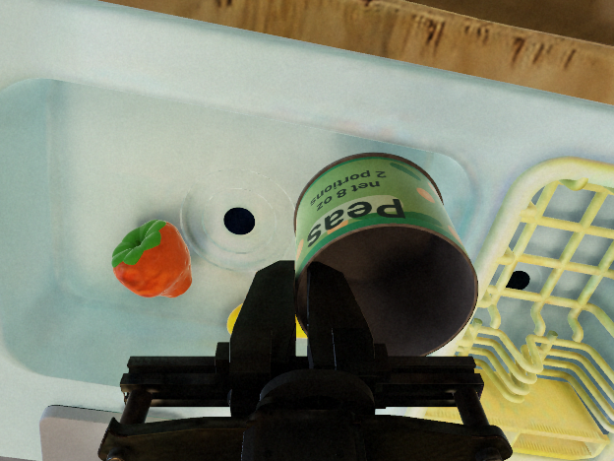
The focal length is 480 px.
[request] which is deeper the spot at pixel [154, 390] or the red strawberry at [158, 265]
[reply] the red strawberry at [158, 265]
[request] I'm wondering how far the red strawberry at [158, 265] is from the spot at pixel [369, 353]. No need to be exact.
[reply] 15 centimeters
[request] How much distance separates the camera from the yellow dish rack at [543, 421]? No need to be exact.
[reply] 28 centimeters
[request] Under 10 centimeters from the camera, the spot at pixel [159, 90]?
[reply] nope
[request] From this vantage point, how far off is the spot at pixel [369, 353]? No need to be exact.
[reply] 13 centimeters
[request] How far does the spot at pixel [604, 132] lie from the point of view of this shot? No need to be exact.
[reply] 19 centimeters
